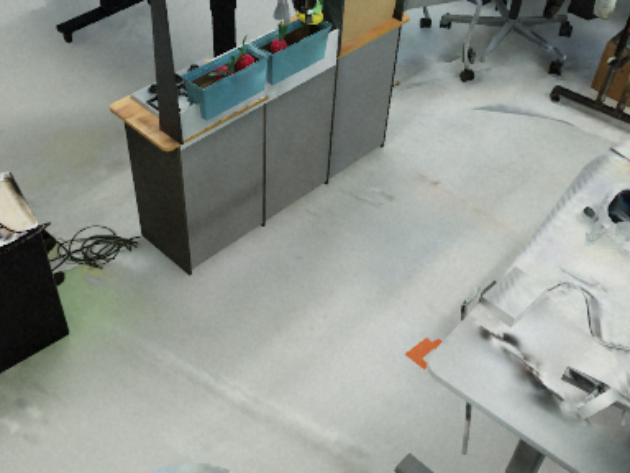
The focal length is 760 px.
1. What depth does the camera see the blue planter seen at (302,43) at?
2.31 m.
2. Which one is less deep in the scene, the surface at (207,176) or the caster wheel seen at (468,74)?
The surface at (207,176).
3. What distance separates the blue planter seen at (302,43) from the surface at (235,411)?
1.12 m.
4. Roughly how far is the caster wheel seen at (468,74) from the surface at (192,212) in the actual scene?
1.65 m.
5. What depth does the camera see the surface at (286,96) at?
2.46 m.
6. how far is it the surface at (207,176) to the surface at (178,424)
0.76 m.
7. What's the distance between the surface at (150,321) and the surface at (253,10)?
2.03 m.
